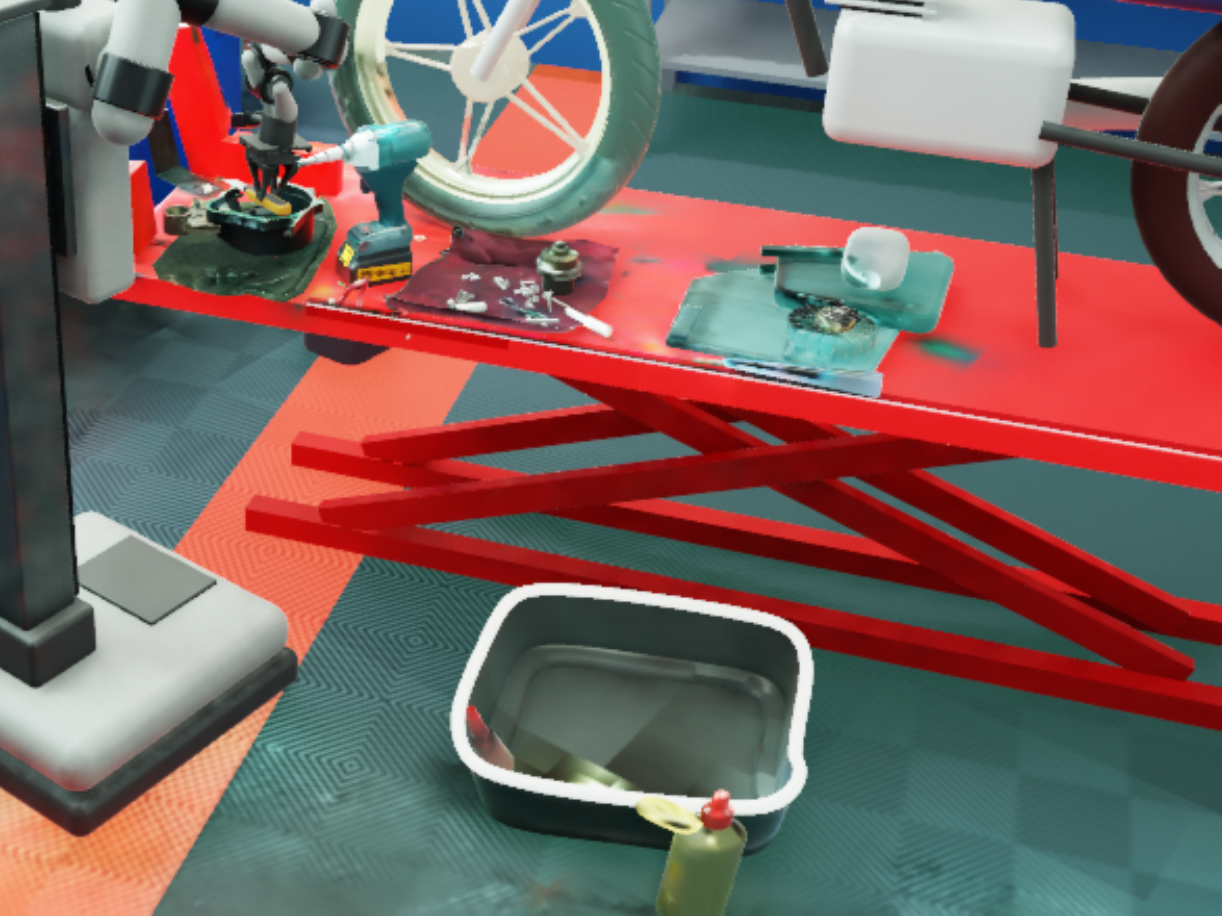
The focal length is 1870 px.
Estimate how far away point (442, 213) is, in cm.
309.1
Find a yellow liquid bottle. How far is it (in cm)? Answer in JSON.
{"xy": [708, 856], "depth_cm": 255.1}
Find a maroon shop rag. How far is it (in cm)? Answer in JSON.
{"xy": [600, 263], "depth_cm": 298.8}
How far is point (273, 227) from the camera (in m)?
2.959
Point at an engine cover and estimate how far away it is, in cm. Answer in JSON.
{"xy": [250, 223], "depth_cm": 295.8}
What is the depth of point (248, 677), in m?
2.931
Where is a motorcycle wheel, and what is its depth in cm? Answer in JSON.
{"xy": [623, 19], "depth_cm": 282.5}
